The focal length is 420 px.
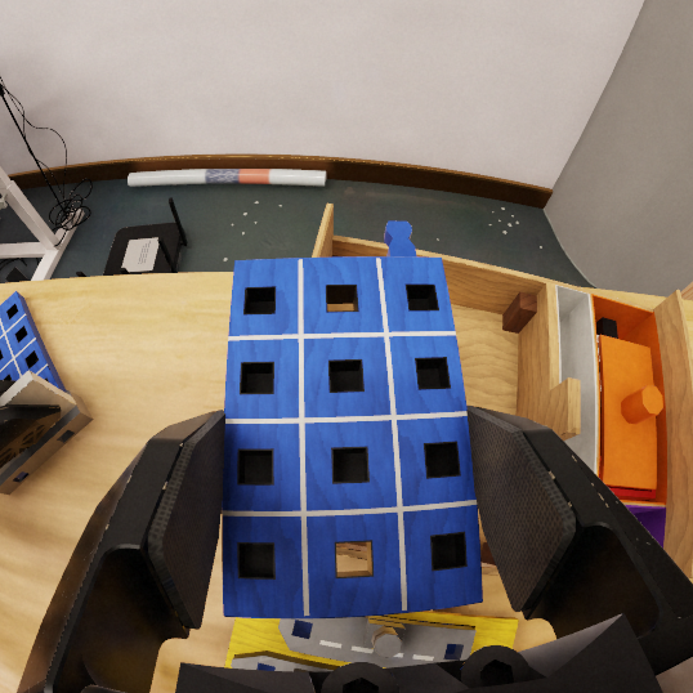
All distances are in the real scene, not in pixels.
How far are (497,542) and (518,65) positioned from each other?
101.2 centimetres

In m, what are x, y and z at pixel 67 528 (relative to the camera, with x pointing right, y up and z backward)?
(-0.141, -0.093, -0.168)

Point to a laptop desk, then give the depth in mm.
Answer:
(48, 250), 1010 mm

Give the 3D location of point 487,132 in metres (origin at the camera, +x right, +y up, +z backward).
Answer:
(0.363, 0.545, -0.942)

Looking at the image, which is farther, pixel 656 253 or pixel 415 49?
pixel 656 253

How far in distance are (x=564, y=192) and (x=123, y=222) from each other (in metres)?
1.26

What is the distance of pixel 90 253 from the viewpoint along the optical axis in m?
1.04

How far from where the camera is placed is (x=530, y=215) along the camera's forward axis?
113.2 cm

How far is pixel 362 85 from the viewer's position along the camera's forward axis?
863 mm

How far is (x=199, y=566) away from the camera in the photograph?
66mm

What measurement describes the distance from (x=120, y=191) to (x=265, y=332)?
4.357 feet

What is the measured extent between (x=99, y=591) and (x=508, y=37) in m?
1.02

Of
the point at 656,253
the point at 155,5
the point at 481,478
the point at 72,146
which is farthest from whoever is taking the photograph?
the point at 72,146

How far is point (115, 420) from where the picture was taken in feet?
0.63

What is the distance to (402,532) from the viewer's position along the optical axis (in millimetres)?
89

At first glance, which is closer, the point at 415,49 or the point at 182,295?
the point at 182,295

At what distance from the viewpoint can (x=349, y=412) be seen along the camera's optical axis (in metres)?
0.10

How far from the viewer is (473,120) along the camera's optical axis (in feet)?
3.01

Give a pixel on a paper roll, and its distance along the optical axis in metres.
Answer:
(242,179), 1.107 metres
